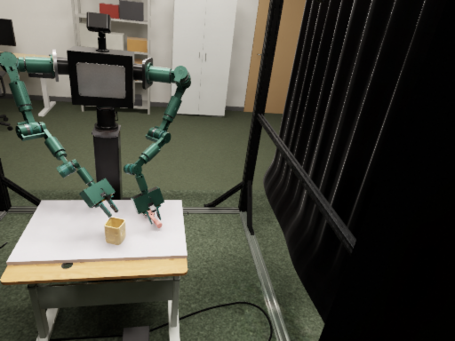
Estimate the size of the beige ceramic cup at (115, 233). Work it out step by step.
Physical size ≈ 13.4 cm
Endpoints: (115, 217), (115, 244)
Apparent size = 244 - 217 = 27 px
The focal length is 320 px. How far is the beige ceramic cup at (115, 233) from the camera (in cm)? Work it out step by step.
Depth = focal length * physical size / apparent size = 320 * 13.4 / 27 = 158.8 cm
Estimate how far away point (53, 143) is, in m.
1.602
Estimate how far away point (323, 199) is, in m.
1.521
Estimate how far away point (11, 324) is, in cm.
185.0
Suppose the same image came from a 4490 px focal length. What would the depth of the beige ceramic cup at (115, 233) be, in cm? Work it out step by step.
Depth = focal length * physical size / apparent size = 4490 * 13.4 / 27 = 2228.4 cm
